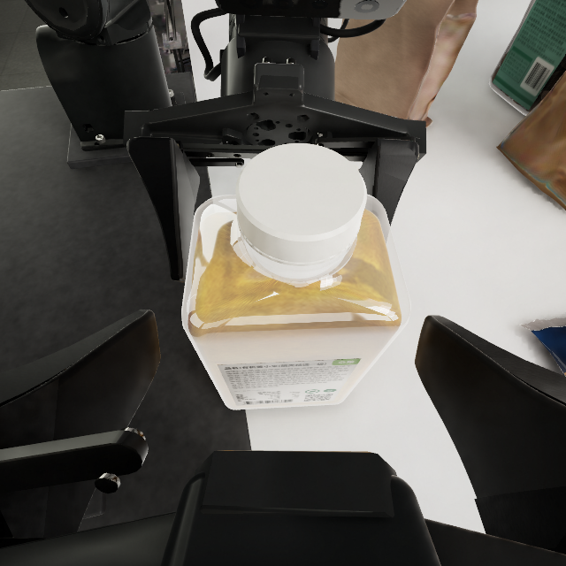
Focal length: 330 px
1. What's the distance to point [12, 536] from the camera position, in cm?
6.2 cm
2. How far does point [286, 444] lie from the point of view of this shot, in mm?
200 mm
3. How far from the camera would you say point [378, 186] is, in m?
0.169 m
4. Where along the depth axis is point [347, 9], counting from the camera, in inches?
5.1 in
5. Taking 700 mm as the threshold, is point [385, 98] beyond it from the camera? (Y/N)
N
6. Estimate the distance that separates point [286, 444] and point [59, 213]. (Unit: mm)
269 mm
